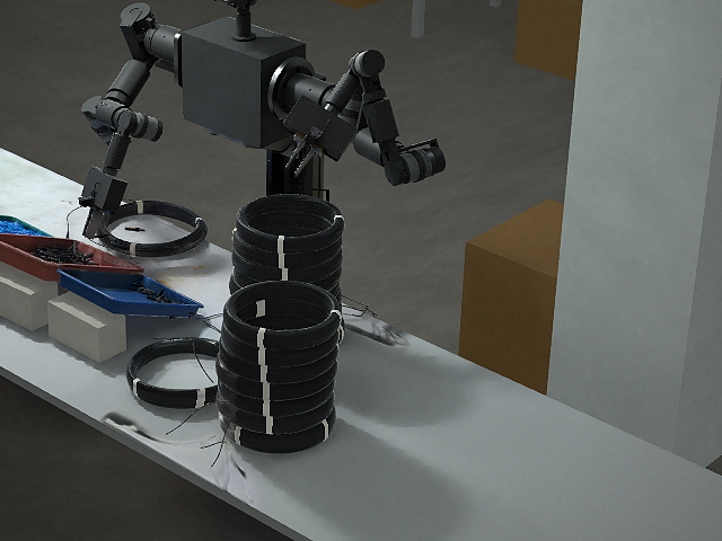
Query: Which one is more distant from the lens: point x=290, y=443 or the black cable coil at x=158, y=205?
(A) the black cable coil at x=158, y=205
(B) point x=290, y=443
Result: A
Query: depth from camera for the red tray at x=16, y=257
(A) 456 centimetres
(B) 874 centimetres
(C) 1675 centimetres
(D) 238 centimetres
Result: A
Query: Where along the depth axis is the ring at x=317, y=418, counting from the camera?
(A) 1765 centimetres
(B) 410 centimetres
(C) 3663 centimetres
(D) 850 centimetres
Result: B
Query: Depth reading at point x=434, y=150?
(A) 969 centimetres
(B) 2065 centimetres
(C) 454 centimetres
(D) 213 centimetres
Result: C
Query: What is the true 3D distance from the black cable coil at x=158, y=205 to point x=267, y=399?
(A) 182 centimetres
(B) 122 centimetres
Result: B
